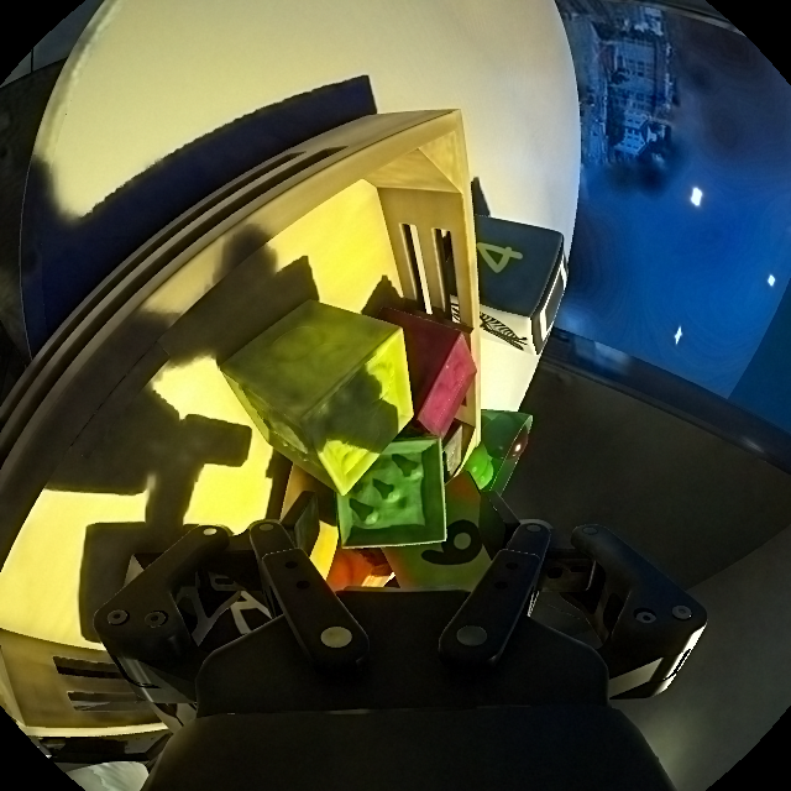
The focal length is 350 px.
**Before I do anything, I need to know how wide the yellow-green block at (312, 412) is. Round it.**
Looks like 7 cm.

**Depth to the yellow-green block at (312, 412), please. Round it.**
I'd estimate 10 cm.

